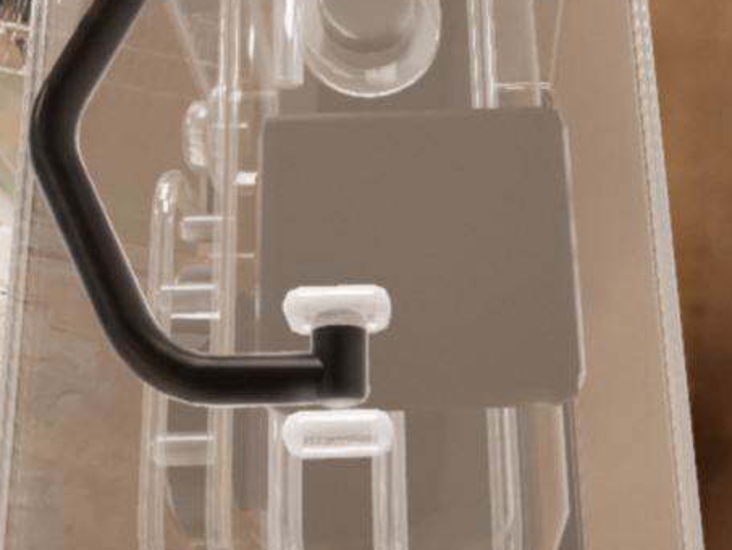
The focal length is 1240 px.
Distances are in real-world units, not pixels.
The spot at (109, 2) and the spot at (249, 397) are 0.04m apart.
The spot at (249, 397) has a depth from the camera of 0.09m.
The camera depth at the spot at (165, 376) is 0.09m.
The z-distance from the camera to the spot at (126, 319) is 0.09m.
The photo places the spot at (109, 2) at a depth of 0.10m.
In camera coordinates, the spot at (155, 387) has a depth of 0.09m.
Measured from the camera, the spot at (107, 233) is 0.10m away.
